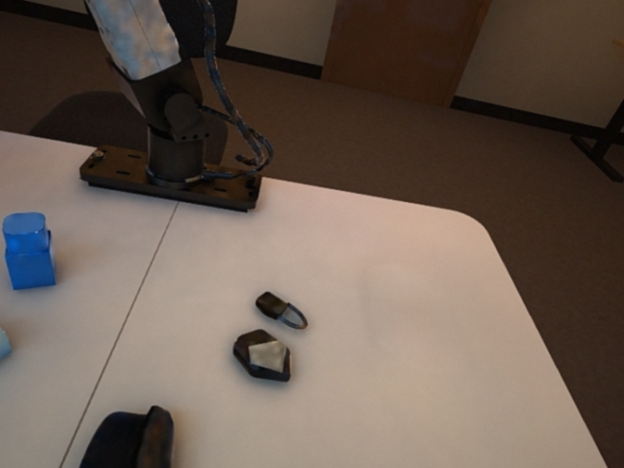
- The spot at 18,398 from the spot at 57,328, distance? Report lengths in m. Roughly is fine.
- 0.06 meters
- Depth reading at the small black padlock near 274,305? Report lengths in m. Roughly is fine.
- 0.41 meters
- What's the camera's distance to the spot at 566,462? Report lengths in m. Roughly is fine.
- 0.35 meters
